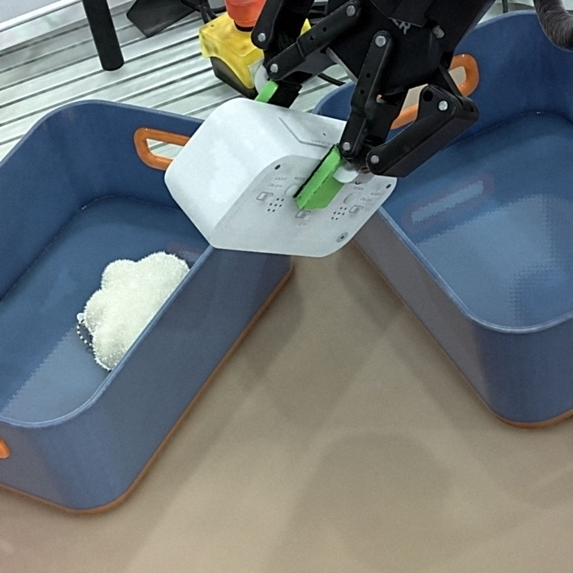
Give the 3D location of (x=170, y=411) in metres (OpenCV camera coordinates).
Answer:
(-0.074, 0.080, 1.019)

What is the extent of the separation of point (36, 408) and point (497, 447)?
0.307 metres

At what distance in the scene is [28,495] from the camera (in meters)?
1.014

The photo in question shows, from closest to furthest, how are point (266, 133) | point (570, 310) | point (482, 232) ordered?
point (266, 133) → point (570, 310) → point (482, 232)

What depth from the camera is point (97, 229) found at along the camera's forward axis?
46.38 inches

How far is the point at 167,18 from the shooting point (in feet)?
5.373

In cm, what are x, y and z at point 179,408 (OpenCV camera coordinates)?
(-6.9, 7.9, 102.8)

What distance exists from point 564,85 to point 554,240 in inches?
5.37

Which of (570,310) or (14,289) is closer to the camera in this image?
(570,310)

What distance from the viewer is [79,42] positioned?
1649mm

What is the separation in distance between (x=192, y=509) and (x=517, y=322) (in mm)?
241

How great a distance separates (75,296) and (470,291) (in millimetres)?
282

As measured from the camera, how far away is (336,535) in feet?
3.118

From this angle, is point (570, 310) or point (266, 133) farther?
point (570, 310)

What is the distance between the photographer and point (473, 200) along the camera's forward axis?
1118 millimetres

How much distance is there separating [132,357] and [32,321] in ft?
0.585

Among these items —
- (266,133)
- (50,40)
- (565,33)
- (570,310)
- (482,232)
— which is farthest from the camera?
(50,40)

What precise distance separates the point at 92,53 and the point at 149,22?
0.067 metres

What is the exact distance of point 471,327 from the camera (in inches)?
36.76

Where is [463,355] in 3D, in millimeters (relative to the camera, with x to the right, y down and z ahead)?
(109, 43, 986)

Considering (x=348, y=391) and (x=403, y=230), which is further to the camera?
(x=403, y=230)

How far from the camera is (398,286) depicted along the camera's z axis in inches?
41.82

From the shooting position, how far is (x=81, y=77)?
1605 millimetres
